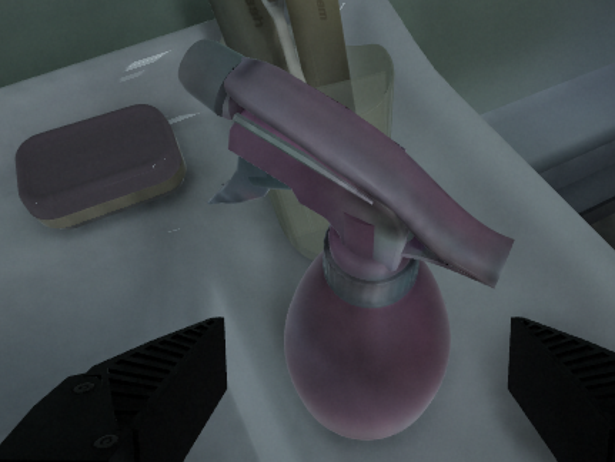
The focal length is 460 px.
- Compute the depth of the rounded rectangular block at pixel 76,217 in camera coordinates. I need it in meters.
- roughly 0.324 meters
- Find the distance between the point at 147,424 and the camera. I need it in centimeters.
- roughly 11.0 centimeters
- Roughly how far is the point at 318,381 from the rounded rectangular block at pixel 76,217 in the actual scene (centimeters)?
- roughly 21.7 centimeters
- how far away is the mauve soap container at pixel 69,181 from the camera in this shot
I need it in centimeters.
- roughly 31.6 centimeters
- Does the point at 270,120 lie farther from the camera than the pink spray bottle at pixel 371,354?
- no
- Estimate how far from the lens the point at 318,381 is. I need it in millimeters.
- roughly 190 millimeters
